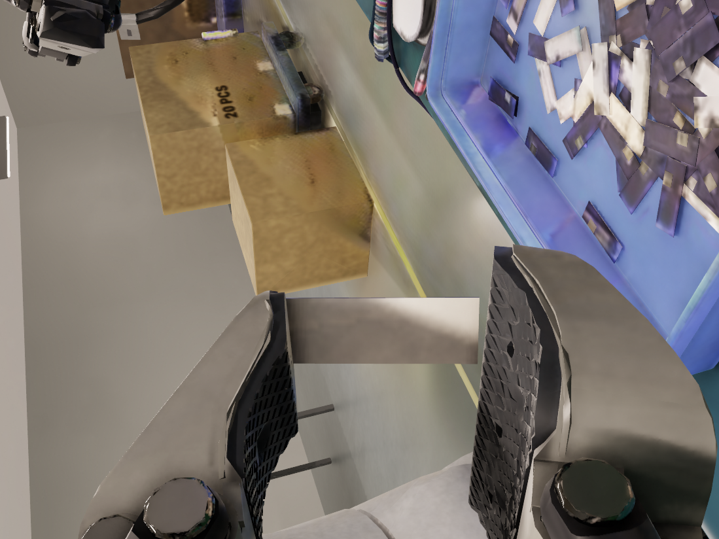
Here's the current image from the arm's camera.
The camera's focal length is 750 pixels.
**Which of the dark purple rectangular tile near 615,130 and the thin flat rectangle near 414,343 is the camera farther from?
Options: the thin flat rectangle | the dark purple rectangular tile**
the dark purple rectangular tile

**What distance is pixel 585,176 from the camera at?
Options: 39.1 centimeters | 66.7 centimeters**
39.1 centimeters

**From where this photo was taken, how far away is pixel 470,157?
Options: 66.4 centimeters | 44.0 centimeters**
44.0 centimeters

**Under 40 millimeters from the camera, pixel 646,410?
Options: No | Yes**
No

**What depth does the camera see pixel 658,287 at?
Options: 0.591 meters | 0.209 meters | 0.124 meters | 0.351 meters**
0.351 meters

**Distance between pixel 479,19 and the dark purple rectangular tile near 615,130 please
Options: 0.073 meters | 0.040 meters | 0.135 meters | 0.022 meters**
0.135 meters

